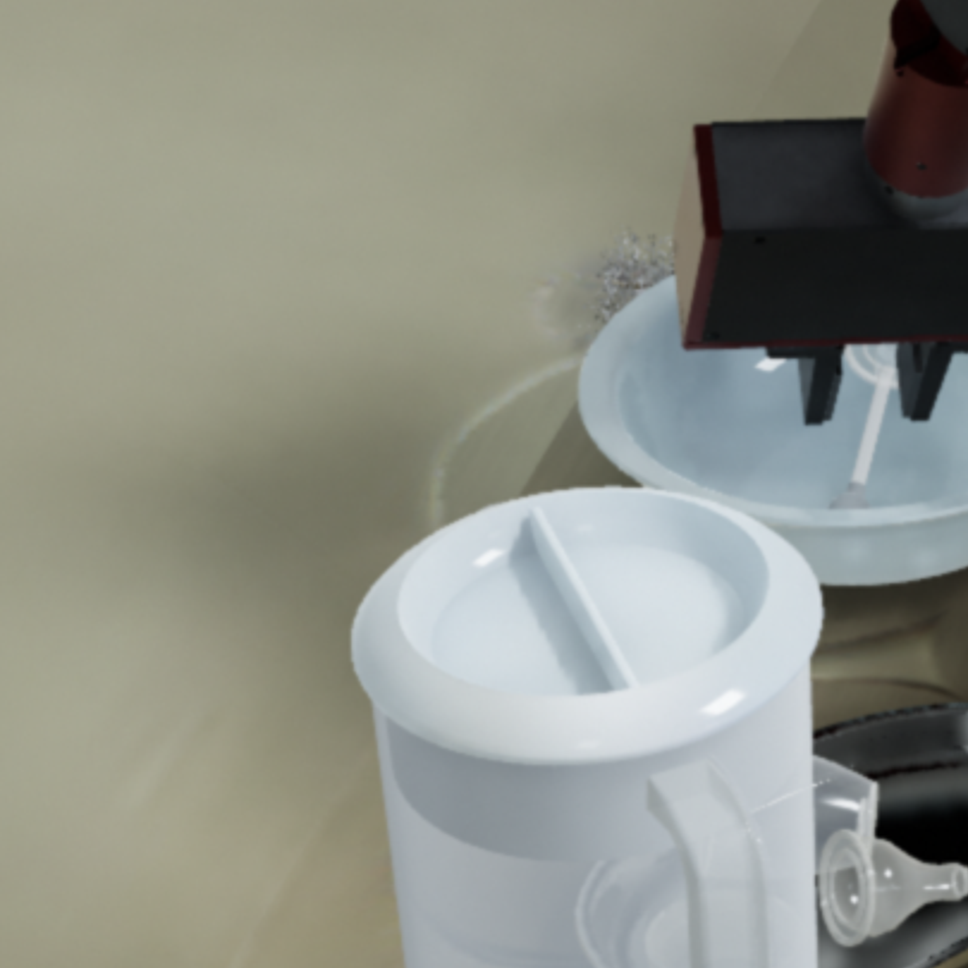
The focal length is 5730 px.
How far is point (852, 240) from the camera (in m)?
1.92
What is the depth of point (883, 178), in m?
1.90
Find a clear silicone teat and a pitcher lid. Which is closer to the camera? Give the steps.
Clear silicone teat: pixel (895, 885), depth ≈ 183.6 cm
Pitcher lid: pixel (472, 632), depth ≈ 164.8 cm
Compare the depths: 164.8 < 183.6
Closer to the camera: pitcher lid
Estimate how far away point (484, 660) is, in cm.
163.5
